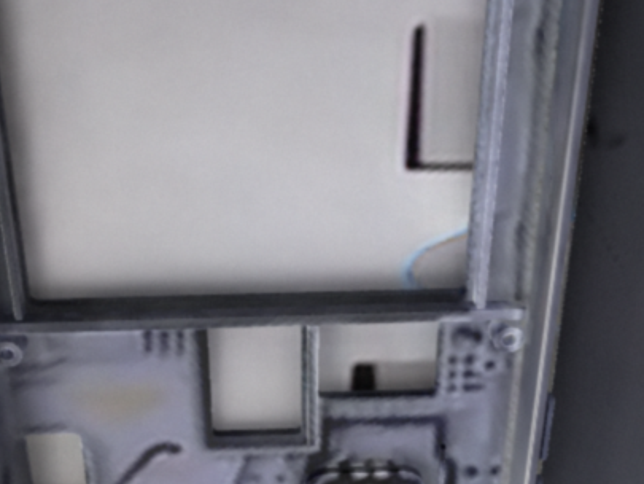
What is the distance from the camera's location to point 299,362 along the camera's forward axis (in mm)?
135

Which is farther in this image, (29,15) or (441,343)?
(441,343)

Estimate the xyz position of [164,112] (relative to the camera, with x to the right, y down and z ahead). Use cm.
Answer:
(-1.8, -1.5, 11.7)

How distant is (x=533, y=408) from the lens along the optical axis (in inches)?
5.16

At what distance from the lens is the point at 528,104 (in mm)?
118

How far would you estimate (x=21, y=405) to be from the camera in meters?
0.13

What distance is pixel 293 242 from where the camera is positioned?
0.13m

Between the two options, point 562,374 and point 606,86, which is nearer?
point 606,86

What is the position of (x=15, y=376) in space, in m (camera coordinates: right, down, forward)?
(-0.040, 0.017, 0.131)

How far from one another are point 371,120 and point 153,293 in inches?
1.40

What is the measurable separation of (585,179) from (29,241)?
7.0cm

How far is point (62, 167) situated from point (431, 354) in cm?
5.3

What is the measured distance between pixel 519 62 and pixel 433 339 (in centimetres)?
3.9

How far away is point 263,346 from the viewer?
133 millimetres

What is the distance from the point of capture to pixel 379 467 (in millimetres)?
142

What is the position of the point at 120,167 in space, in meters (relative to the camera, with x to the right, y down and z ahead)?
(-0.024, -0.009, 0.120)

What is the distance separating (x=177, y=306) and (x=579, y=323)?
0.06 m

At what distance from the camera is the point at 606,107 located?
12.6 cm

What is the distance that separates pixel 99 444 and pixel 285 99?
0.179 ft

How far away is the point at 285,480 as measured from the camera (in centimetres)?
14.2
